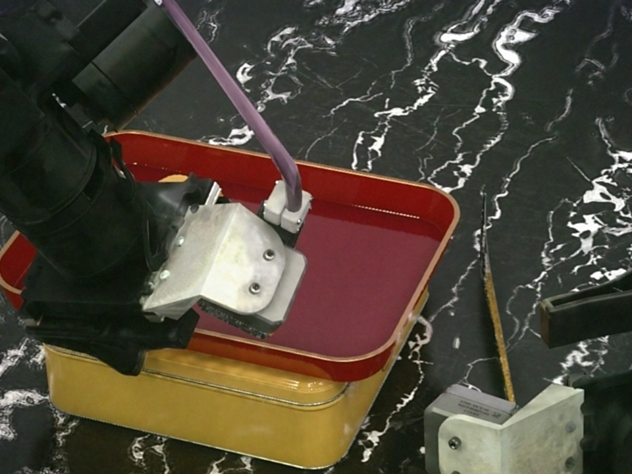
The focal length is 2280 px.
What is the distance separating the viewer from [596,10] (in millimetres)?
1650

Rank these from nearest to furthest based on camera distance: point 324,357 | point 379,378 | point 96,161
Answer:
1. point 96,161
2. point 324,357
3. point 379,378

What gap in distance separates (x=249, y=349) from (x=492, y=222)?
268mm

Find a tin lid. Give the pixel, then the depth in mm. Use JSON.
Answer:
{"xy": [195, 365], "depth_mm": 1257}

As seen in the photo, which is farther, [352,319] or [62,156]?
[352,319]

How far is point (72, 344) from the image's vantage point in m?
1.210

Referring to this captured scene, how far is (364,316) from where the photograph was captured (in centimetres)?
127.9

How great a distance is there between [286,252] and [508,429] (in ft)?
0.518

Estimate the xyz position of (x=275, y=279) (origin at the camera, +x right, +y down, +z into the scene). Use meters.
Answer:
(-0.019, 0.020, 1.099)

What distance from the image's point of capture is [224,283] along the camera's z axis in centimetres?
109.0

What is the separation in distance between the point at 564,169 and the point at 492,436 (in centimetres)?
50.3

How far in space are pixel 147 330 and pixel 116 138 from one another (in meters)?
0.280

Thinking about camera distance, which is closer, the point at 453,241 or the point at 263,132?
the point at 263,132

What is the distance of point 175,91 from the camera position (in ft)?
5.194

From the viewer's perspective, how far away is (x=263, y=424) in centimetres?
126.5

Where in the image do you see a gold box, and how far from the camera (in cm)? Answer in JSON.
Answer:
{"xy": [144, 408], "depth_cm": 129.1}

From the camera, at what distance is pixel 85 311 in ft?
3.772

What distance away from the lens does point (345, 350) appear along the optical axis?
125.6 cm

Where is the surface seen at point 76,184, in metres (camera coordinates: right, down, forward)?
(-0.115, -0.025, 1.097)
